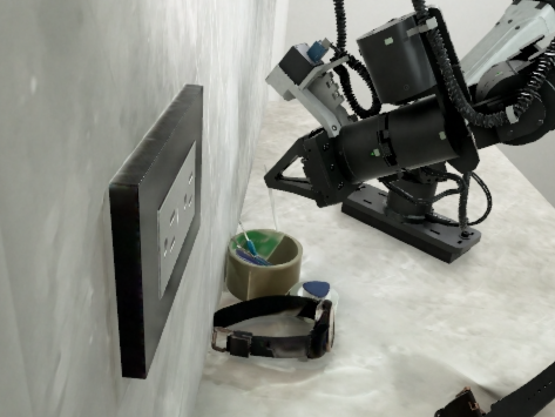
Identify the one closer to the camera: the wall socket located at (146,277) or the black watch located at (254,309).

the wall socket

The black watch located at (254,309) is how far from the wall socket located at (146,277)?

0.361 metres

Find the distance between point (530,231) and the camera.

0.780 metres

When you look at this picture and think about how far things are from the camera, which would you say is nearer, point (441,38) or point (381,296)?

point (441,38)

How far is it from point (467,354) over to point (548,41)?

0.301 metres

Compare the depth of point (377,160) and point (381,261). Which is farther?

point (381,261)

